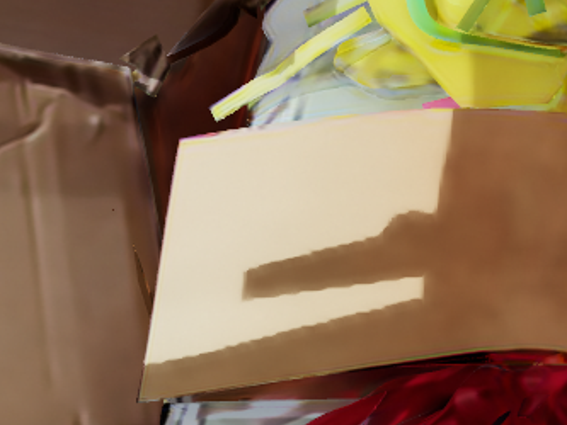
Q1. How far away from the viewer does the surface at column 504, row 420 sit (metres)? Roughly is fine. Format: JSON
A1. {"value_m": 1.8}

Q2. How far from the camera would you say the surface at column 501, row 291 is (metres)? Roughly is fine. Format: JSON
A2. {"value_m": 1.9}

Q3. Distance between the surface at column 399, row 164 and the surface at column 203, row 276 please
Report lengths in metres. Roughly is fine. Format: JSON
A3. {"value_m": 0.1}

